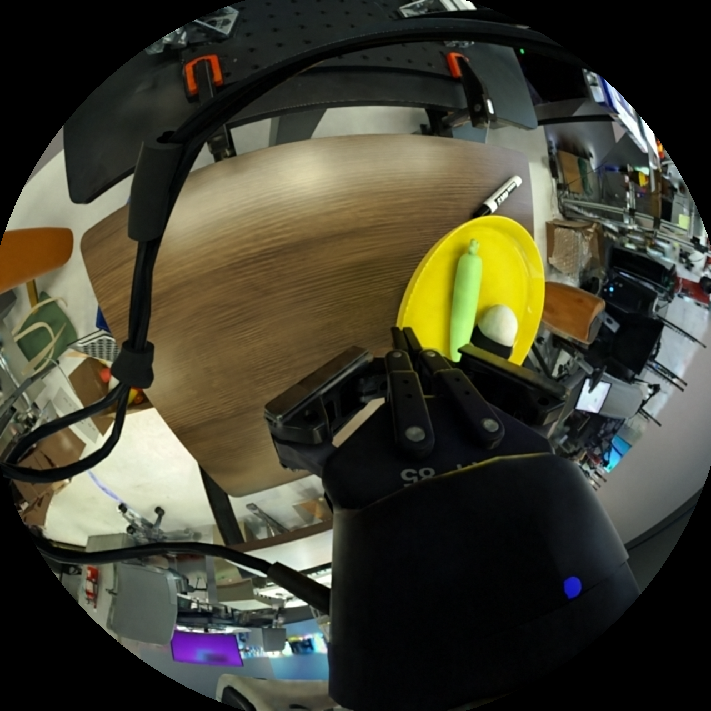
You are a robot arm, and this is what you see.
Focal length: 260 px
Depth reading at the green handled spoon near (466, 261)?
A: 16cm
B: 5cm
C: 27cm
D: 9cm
A

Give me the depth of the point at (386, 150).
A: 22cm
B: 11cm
A

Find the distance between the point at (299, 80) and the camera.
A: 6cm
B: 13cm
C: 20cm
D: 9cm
B

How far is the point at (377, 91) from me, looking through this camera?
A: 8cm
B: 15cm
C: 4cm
B

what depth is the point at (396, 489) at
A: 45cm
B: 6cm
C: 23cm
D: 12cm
B

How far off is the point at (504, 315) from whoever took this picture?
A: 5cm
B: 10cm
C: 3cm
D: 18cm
D

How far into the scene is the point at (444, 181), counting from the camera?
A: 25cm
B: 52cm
A

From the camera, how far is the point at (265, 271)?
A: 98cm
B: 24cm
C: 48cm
B

